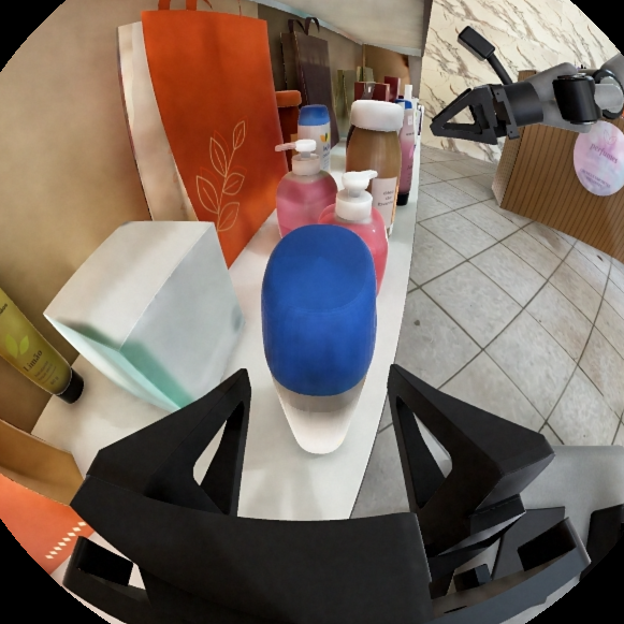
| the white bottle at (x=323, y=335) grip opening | 3.1 centimetres. |
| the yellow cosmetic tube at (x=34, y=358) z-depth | 12.2 centimetres. |
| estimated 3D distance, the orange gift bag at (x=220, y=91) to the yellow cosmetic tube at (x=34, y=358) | 29.5 centimetres. |
